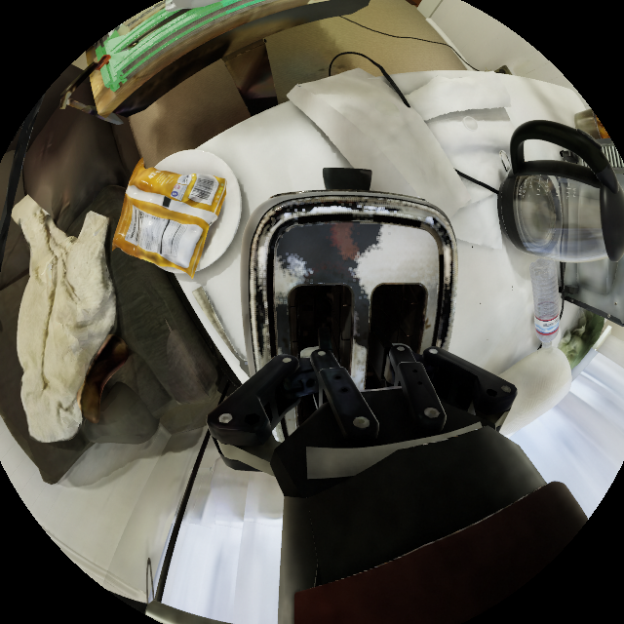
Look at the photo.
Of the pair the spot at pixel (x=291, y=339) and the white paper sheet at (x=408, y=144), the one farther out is the white paper sheet at (x=408, y=144).
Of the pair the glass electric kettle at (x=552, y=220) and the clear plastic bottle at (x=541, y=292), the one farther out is the clear plastic bottle.
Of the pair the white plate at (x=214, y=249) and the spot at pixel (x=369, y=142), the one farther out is the white plate at (x=214, y=249).
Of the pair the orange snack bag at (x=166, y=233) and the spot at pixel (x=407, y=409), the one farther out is the orange snack bag at (x=166, y=233).
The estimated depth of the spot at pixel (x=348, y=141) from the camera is 22.9 cm.
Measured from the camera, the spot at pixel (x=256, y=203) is 28.2 cm away.
